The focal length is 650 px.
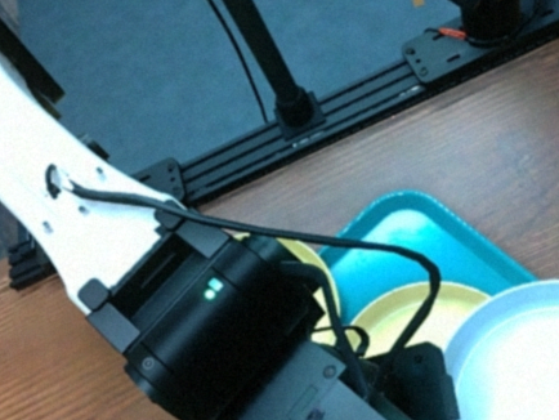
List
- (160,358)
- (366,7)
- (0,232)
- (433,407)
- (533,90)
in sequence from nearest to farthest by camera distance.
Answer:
(160,358), (433,407), (533,90), (0,232), (366,7)

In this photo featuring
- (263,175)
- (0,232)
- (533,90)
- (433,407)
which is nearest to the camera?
(433,407)

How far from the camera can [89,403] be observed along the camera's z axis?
709mm

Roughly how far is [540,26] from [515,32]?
29mm

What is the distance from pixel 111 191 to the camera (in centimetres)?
30.0

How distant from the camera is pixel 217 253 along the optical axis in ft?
0.92

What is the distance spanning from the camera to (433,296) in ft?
0.98

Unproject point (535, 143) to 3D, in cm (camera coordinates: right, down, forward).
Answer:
(26.8, -7.0, 68.0)

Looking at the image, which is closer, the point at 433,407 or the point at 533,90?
the point at 433,407

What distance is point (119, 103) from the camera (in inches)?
80.90

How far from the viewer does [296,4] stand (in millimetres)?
2003

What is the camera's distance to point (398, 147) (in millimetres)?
735

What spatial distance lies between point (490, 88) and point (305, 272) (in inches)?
20.74

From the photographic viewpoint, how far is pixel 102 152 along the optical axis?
0.70 metres

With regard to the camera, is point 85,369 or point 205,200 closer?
point 85,369

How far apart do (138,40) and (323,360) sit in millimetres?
2047

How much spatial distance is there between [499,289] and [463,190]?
0.12 meters

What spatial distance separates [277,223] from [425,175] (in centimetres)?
17.3

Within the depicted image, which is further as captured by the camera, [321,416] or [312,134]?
[312,134]

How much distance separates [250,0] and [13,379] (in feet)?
1.65

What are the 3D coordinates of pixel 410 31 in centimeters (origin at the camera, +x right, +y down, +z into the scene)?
(36.1, -49.3, 179.3)

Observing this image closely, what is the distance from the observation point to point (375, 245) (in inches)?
11.04

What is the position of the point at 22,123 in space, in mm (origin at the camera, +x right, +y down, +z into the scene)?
(-126, -43, 322)
